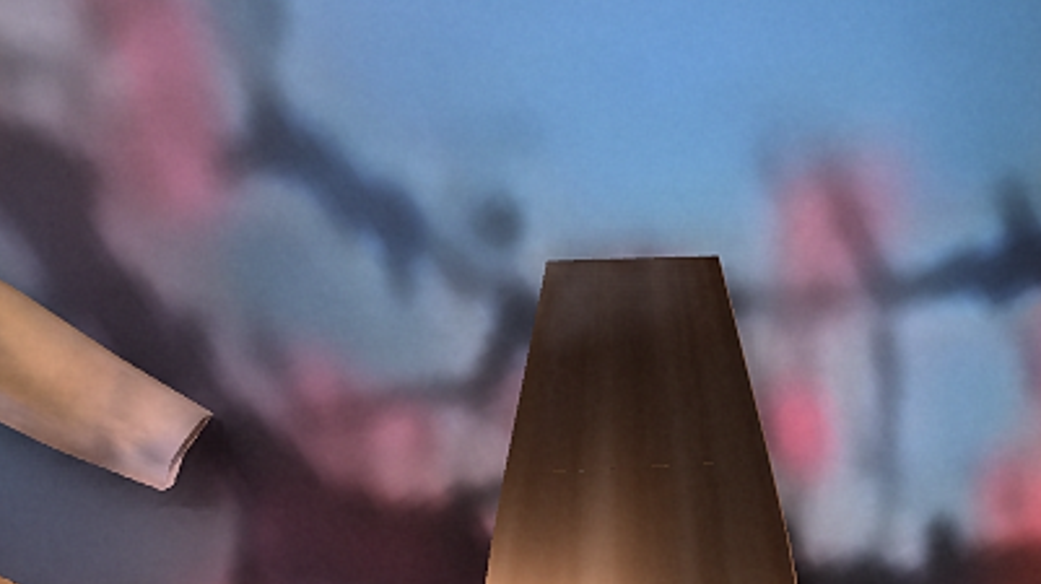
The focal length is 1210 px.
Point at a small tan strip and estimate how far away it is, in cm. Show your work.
Position in the image: (42, 390)
Edge pixels: (5, 423), (63, 322)
Size in the image = sqrt((63 - 5)^2 + (423 - 322)^2) = 116 px
Physical size: about 1.0 cm
Depth = focal length * physical size / size in the image = 1210 * 1.0 / 116 = 10.4 cm
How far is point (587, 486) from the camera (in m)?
0.107
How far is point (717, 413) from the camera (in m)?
0.106
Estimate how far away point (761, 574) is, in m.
0.108
